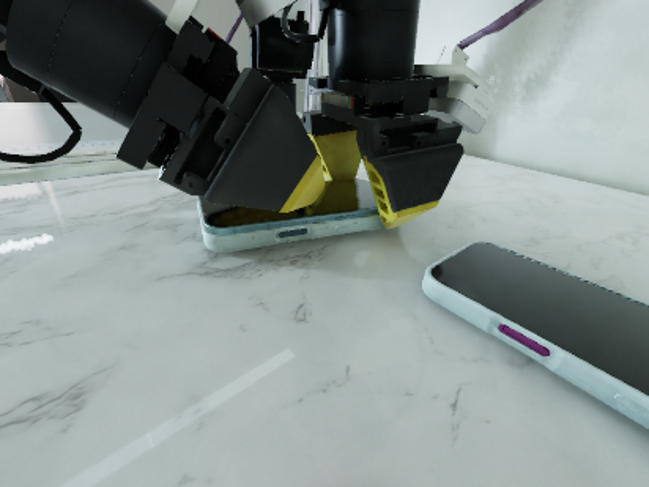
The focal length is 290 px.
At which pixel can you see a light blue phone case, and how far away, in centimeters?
[632,407], 9.9 centimeters

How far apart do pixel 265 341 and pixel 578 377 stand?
12.2 centimetres

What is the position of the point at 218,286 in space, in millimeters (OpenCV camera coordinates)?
(-55, 22, 152)

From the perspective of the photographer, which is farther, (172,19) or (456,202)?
(456,202)

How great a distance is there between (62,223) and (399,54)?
24.3cm

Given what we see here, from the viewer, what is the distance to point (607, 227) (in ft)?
0.857

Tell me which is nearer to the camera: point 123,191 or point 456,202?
point 123,191

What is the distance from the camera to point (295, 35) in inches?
7.30

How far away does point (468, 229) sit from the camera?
0.237 metres

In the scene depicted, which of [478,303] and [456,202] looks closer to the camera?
[478,303]

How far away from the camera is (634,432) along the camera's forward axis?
3.87 inches

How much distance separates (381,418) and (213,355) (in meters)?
0.067

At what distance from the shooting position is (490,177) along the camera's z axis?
389mm

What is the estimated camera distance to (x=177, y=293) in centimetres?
14.4

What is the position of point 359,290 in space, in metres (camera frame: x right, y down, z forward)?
(0.019, 0.026, 0.157)

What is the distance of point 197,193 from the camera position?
0.458 feet

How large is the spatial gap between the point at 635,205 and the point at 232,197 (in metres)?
0.430

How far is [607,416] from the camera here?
4.04 inches
